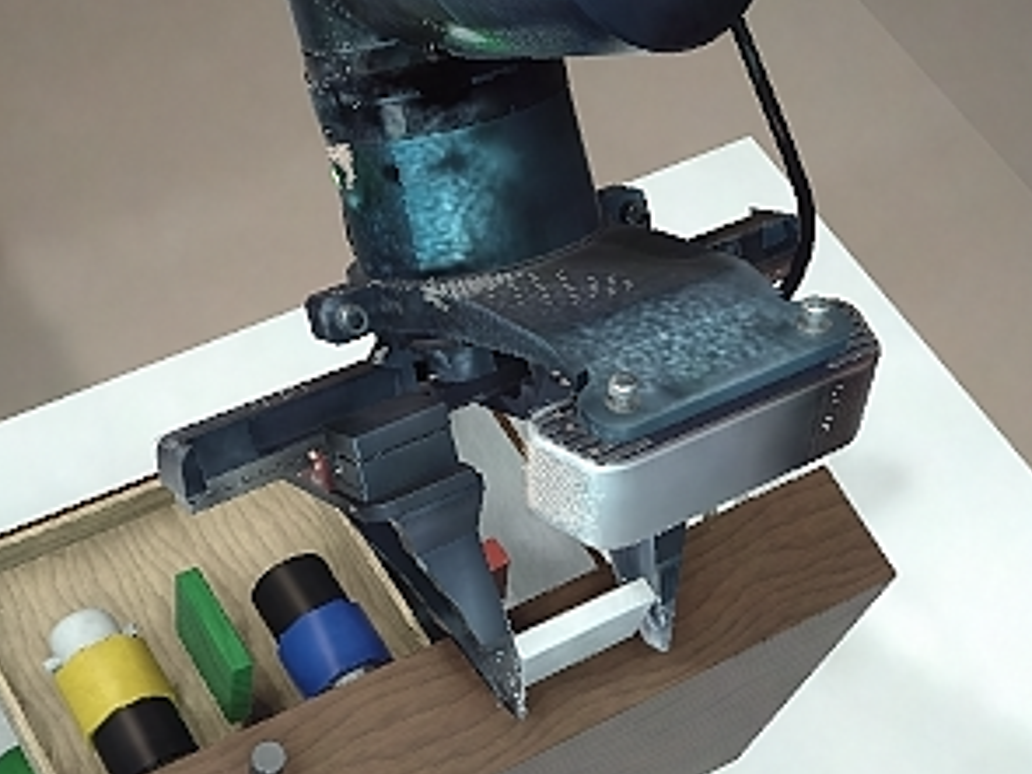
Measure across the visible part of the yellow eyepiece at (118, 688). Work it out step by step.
Physical size ≈ 3.1 cm
Endpoints: (70, 714), (160, 668)
Apparent size = sqrt((160 - 70)^2 + (714 - 668)^2) = 101 px
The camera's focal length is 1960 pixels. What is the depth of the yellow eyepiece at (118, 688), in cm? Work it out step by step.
Depth = focal length * physical size / apparent size = 1960 * 3.1 / 101 = 60.2 cm
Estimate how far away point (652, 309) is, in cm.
39.3
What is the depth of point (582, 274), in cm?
41.2
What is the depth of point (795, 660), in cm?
56.4
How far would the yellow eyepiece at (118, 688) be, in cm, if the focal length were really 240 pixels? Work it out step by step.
Depth = focal length * physical size / apparent size = 240 * 3.1 / 101 = 7.4 cm
